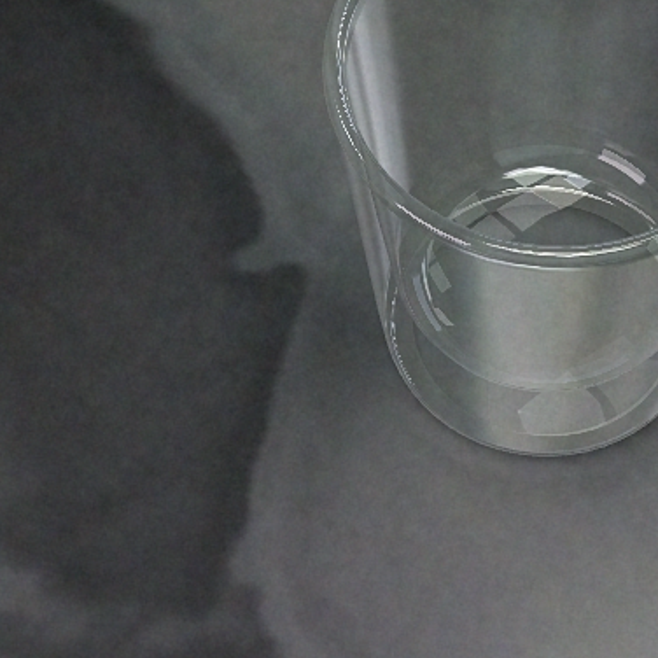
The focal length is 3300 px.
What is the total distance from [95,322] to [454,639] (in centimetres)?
6.2

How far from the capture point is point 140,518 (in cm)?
40.4

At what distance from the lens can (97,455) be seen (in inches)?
16.08

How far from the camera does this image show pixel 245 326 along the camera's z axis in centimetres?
41.6

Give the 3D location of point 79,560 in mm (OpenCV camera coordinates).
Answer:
(-30, 28, 402)

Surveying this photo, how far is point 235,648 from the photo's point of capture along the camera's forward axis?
1.298 feet

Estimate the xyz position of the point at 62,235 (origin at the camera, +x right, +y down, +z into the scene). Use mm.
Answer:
(-34, -12, 424)

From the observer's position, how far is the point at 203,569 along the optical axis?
0.401 meters

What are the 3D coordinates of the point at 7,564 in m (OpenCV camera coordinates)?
(-0.039, 0.028, 0.402)

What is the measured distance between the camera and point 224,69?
17.12 inches

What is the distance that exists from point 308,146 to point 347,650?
0.232ft

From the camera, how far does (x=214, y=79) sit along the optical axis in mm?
434

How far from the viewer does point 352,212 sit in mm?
424

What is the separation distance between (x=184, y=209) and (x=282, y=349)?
24 mm

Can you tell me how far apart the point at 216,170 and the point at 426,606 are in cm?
6.7

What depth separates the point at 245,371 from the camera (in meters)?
0.413
